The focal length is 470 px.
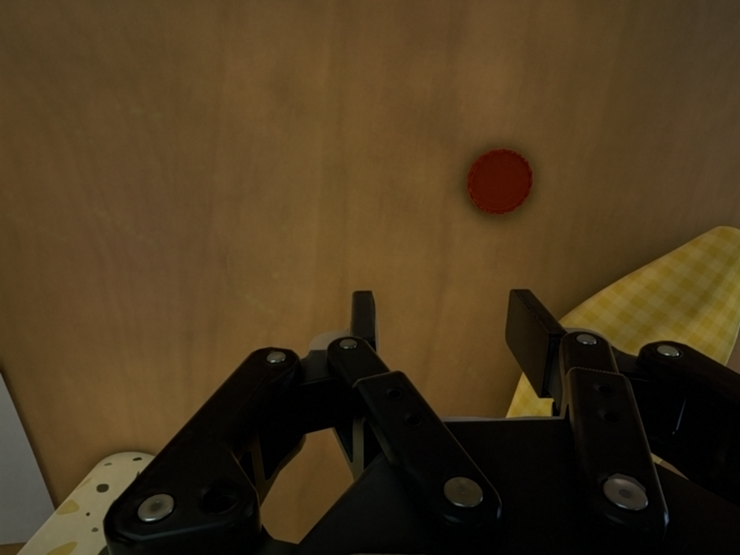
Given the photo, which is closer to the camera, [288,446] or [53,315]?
[288,446]

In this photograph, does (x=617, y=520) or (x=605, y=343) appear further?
(x=605, y=343)

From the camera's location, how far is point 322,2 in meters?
0.203

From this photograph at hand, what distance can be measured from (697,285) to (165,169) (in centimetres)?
25.1

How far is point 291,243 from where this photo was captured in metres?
0.240

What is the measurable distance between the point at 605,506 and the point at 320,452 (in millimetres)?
237

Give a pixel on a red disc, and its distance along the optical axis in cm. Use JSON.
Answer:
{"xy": [502, 180], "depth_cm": 22.9}

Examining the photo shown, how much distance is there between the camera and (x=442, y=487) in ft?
0.239

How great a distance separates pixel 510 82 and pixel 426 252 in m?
0.089

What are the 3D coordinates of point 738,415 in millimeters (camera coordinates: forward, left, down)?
(99, -78, 29)

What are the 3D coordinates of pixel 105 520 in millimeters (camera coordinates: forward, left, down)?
(73, 41, 38)

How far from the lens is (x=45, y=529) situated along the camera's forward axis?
0.734ft

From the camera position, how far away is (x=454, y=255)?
0.807 ft

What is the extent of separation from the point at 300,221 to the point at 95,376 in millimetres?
146

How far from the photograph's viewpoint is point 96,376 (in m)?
0.261

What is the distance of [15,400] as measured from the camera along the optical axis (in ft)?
0.866

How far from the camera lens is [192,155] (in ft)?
0.731

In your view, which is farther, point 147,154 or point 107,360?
point 107,360
